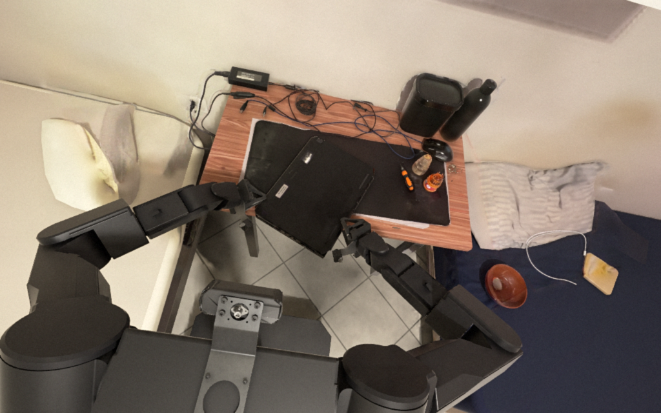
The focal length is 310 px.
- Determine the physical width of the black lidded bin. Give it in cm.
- About 16.5 centimetres.
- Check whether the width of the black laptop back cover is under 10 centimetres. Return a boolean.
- False
